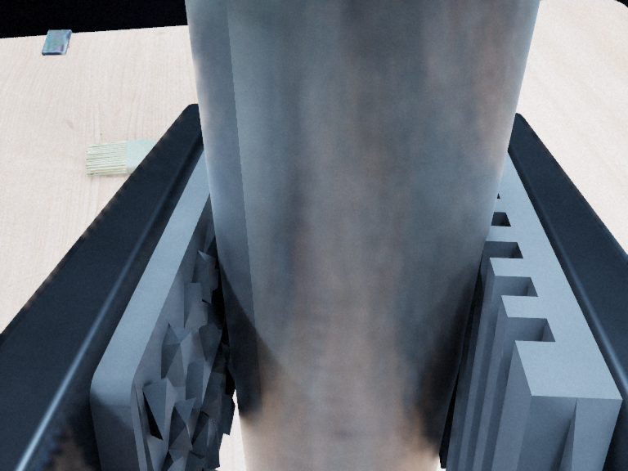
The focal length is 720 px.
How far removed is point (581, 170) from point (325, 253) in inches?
19.25

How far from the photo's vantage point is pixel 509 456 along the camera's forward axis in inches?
1.41

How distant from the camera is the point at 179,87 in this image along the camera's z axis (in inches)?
22.31

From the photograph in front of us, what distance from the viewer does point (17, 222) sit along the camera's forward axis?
1.467 ft

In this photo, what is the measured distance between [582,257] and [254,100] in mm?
22

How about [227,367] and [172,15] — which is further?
[172,15]

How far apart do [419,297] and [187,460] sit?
19 millimetres

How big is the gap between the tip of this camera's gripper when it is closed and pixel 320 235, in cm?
3.4

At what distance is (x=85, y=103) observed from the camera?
54.9cm

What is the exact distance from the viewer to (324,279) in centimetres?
4.0

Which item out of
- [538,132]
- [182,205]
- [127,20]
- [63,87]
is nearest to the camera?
[182,205]

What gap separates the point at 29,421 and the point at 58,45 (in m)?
0.64

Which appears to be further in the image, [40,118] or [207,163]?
[40,118]

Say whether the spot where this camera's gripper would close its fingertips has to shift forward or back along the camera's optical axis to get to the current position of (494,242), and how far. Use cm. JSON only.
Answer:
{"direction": "back", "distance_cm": 2.7}

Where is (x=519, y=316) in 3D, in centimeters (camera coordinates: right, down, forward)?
(1.1, 0.4, 3.7)

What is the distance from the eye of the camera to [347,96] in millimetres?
32

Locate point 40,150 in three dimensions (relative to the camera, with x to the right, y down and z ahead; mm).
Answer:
(-191, -59, 503)

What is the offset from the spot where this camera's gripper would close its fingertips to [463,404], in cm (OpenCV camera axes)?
(0.7, 1.3, -2.1)

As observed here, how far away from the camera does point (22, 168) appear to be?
1.599 feet

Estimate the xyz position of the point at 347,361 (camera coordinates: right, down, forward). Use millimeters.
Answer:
(2, 8, 45)

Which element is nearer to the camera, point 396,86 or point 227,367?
point 396,86

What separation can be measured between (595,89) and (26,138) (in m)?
0.43

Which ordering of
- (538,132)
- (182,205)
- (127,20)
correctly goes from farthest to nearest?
1. (127,20)
2. (538,132)
3. (182,205)

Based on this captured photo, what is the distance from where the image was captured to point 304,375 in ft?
0.15

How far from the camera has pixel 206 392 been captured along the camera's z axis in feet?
0.17

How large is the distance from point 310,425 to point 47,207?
1.452 feet

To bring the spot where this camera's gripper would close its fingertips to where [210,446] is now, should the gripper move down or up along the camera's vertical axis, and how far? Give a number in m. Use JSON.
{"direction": "down", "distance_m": 0.017}
